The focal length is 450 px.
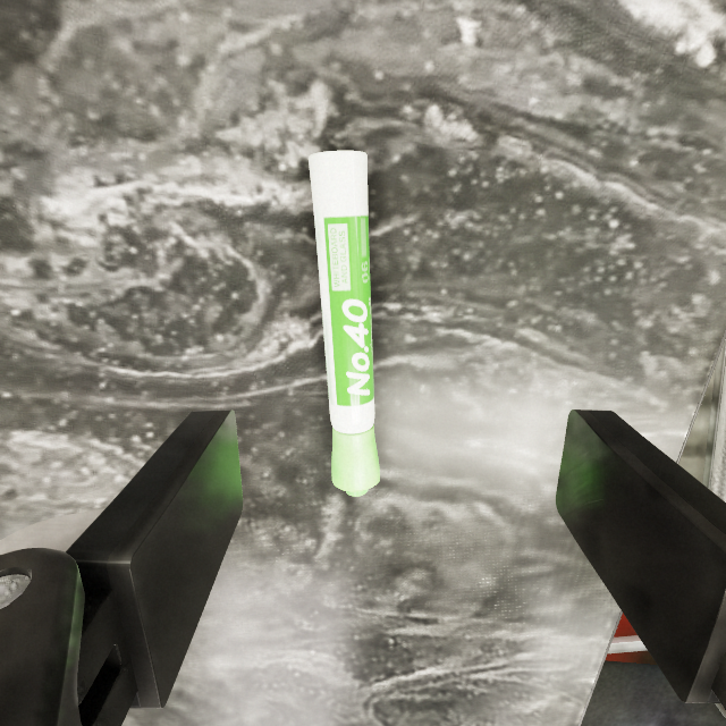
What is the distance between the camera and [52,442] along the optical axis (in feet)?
0.596

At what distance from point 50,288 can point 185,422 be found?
12.6 cm

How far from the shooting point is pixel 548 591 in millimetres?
205

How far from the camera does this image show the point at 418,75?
141 millimetres

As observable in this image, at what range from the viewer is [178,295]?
0.163 meters

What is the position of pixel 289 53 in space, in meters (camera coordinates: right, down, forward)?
(-0.023, -0.096, 0.140)

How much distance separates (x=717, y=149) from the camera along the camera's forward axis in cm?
14.8

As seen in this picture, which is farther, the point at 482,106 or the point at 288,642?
the point at 288,642

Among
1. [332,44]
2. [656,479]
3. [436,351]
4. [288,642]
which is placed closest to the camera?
[656,479]

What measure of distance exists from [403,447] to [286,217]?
0.098m

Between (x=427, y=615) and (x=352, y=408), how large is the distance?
0.388ft

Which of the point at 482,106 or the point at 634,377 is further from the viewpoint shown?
the point at 634,377

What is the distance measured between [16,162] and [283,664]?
23.6cm

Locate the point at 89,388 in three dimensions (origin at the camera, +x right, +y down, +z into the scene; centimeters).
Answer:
(-10.6, 1.0, 17.4)

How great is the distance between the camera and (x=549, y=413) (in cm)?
17.7

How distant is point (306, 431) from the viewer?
7.09 inches

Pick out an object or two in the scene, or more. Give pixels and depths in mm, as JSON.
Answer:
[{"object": "green pen", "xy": [346, 361], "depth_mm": 152}]

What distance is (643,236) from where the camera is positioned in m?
0.157
